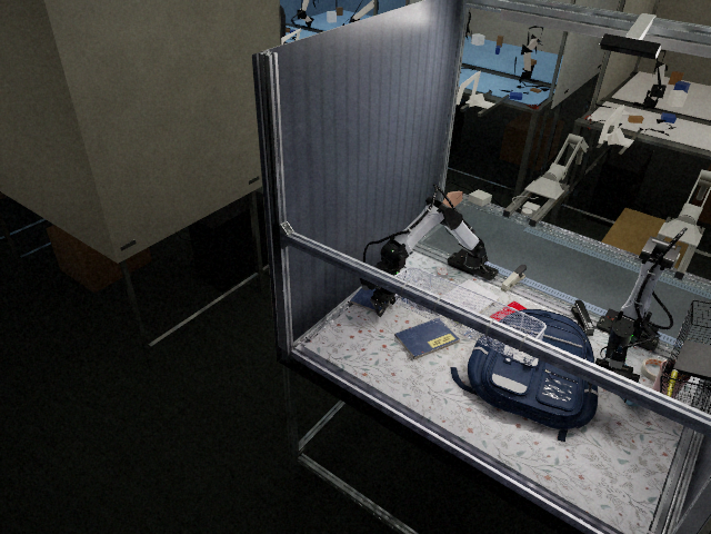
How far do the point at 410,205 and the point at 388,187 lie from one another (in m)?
0.25

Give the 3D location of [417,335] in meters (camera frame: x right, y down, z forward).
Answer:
(0.212, 0.234, 1.941)

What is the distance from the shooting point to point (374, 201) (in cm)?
205.6

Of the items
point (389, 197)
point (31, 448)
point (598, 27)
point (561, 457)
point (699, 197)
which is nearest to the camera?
point (561, 457)

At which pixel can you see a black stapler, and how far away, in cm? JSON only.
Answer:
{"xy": [581, 318], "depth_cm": 200.8}

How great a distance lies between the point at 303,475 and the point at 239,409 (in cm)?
46.5

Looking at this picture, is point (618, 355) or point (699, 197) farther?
point (699, 197)

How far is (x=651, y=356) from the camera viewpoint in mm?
1909

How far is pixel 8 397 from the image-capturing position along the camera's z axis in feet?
8.69

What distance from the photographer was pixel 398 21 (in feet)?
5.78

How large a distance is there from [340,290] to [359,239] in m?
0.21

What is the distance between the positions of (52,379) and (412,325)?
6.099ft

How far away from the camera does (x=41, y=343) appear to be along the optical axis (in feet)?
9.64

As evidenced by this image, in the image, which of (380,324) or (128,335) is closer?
(380,324)

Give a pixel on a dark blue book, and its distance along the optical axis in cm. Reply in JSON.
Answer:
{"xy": [440, 335], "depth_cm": 194.4}

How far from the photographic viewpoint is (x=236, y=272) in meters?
3.33

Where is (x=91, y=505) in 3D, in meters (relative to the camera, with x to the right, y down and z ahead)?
(-1.042, 0.941, 2.234)

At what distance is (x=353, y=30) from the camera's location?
160.1cm

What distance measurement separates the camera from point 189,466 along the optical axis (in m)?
2.38
